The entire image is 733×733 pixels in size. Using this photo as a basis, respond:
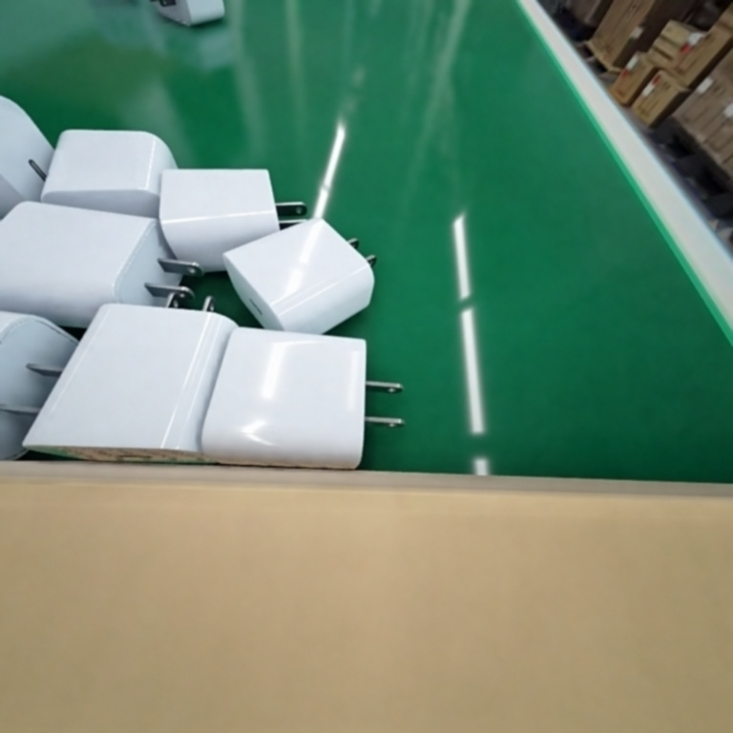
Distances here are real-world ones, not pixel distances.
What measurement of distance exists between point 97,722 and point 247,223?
124 millimetres

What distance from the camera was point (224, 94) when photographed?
0.199m

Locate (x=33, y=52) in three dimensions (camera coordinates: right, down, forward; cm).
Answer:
(-23.2, -21.9, 18.8)

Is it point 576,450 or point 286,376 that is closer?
point 286,376

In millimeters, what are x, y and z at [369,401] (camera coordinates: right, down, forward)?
(1, 14, 109)

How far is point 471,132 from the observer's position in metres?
0.232

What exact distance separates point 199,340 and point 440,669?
0.087 meters

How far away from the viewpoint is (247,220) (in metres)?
0.108

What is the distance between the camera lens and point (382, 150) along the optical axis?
19.7 centimetres

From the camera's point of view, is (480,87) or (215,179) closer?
(215,179)

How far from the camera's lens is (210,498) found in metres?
0.030

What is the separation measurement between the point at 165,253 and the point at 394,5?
544 mm

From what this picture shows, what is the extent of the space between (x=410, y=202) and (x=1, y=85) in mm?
262

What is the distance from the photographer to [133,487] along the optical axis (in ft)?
0.097

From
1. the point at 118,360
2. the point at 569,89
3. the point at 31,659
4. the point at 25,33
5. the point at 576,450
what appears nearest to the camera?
the point at 31,659

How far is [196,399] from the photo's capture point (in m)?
0.074

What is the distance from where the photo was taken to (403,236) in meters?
0.157
